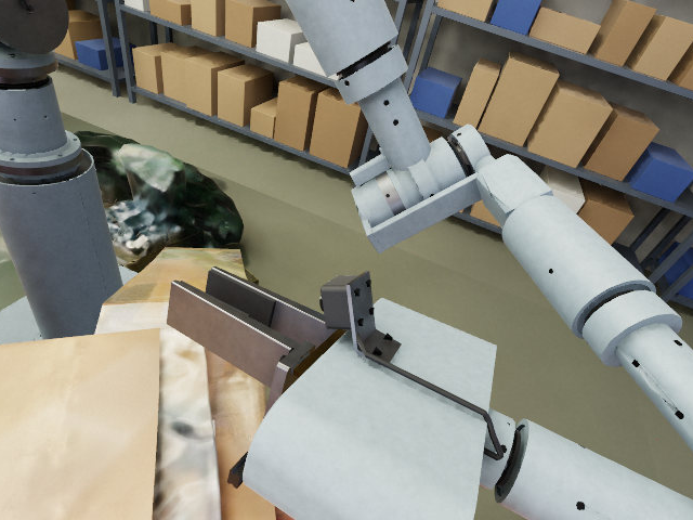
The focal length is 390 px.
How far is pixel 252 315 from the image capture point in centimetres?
25.1

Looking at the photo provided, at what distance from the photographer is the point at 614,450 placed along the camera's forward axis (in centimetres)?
148.0

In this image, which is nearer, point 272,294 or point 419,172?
point 272,294

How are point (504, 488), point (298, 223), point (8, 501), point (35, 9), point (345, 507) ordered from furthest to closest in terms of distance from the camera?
point (298, 223)
point (35, 9)
point (8, 501)
point (504, 488)
point (345, 507)

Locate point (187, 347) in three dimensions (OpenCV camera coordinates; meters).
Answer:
(-0.125, 0.069, 0.314)

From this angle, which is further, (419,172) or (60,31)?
(60,31)

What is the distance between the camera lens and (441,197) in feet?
1.178

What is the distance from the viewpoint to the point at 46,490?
0.710ft

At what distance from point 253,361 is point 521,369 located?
5.781ft

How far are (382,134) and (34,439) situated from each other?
336mm

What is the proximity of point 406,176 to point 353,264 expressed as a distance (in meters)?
1.640

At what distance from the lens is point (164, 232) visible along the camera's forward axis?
163.7cm

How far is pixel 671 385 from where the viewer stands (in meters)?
0.181

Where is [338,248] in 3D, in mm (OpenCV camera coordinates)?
(-39, -63, 2094)

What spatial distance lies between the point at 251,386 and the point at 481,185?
25.6 centimetres

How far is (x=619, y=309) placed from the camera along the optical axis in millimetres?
207

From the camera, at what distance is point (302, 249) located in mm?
2025

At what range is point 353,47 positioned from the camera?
0.313m

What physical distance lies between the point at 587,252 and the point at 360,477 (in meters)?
0.194

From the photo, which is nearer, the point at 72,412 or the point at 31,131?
the point at 72,412

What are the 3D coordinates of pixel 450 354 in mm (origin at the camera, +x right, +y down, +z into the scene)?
(61, 54, 220)

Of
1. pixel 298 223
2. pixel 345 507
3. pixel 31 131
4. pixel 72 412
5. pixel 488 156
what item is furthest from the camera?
pixel 298 223

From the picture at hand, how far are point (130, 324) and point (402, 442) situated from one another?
266mm
